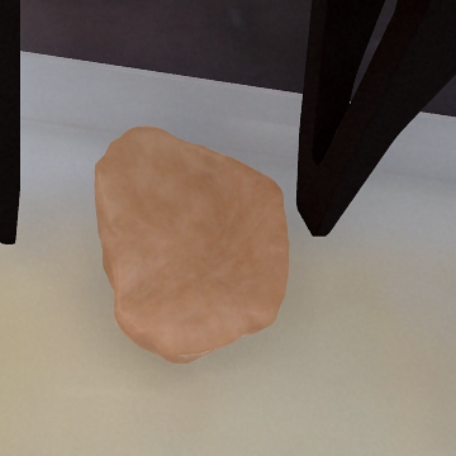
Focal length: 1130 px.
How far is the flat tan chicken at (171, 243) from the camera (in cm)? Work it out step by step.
Actual size ≈ 3.9 cm
Edges: (102, 252), (287, 228)
Size in pixels = √((287 - 102)² + (252 - 228)²) = 187 px
Distance = focal length × actual size / size in pixels = 1130 × 3.9 / 187 = 23.6 cm
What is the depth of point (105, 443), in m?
0.223
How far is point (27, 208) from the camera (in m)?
0.247
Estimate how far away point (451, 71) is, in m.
0.206
